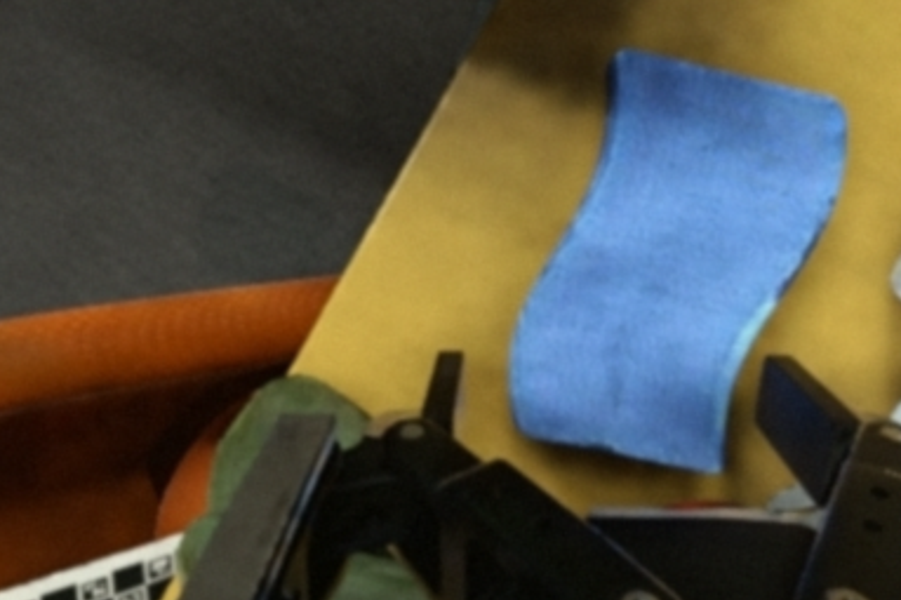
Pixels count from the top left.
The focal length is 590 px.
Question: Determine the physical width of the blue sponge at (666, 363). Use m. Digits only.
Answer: 0.060

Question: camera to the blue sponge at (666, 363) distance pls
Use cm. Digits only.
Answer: 16.0

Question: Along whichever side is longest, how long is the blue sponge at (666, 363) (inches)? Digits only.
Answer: 4.2

